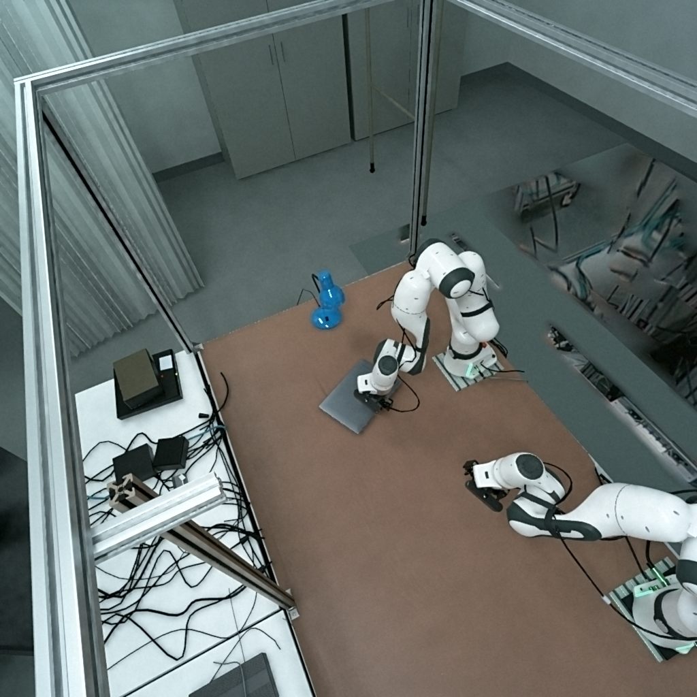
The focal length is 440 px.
Say the depth of the box at pixel (138, 364). Round it. approximately 1.9 m
Say the depth of the blue desk lamp at pixel (331, 301). Round it. approximately 1.8 m
Say the depth of the desk cables at pixel (159, 612). Round it. approximately 1.4 m
